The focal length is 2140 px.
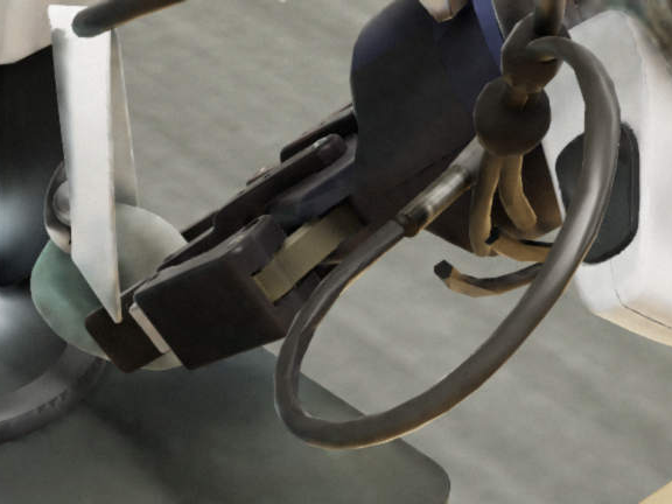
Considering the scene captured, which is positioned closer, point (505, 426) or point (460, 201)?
point (460, 201)

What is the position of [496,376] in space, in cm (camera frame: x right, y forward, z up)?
(14.5, 193.5, -11.2)

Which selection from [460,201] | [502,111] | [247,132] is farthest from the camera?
[247,132]

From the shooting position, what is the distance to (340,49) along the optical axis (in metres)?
2.406

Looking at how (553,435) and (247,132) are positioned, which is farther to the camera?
(247,132)

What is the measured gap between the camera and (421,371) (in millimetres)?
1932

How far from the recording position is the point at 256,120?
2.266m

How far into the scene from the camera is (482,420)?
6.173 ft

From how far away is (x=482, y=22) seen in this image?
0.525m

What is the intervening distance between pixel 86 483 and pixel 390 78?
0.179 m

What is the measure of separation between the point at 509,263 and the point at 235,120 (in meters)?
0.360

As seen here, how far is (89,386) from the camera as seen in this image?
2.244 feet

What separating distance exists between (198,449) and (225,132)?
1.589m

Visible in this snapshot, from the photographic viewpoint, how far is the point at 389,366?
193.4 cm

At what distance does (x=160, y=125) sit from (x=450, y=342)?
451 millimetres

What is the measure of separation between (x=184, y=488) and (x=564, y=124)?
0.678ft

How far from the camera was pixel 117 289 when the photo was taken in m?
0.604

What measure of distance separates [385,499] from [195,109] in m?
1.647

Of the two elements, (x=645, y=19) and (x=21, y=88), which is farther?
(x=21, y=88)

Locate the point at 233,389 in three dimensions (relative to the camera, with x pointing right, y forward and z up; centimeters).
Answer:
(-3.3, 69.1, -4.4)

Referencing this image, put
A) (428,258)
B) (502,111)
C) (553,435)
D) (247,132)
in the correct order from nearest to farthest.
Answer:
(502,111)
(553,435)
(428,258)
(247,132)

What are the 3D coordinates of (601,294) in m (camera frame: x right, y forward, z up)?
(0.060, 0.485, -0.010)

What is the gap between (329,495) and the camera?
65.3 centimetres
